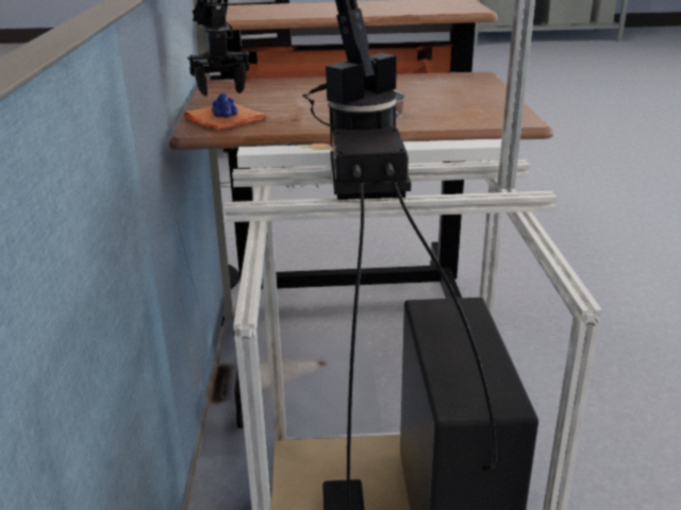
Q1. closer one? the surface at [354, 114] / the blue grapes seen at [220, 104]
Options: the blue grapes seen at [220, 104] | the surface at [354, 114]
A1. the surface at [354, 114]

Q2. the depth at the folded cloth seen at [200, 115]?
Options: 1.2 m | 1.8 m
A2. 1.2 m

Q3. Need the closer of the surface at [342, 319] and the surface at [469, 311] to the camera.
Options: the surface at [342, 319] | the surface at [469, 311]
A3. the surface at [469, 311]

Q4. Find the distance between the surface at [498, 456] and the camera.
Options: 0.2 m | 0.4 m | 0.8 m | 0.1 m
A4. 0.8 m

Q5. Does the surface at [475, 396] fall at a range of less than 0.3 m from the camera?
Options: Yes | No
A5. No

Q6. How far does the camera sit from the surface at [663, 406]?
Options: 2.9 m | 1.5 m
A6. 1.5 m

